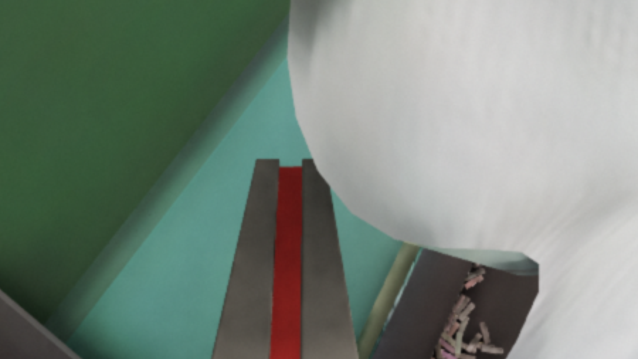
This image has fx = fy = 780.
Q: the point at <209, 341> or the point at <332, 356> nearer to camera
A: Pretty sure it's the point at <332, 356>.
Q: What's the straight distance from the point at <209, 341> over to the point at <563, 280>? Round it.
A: Around 19cm.
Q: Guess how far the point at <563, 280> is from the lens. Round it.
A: It's 13cm away.
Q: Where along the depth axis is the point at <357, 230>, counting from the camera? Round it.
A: Somewhere near 31cm.
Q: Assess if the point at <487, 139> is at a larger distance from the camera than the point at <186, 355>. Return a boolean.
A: False
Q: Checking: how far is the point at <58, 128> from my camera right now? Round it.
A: Depth: 33cm.
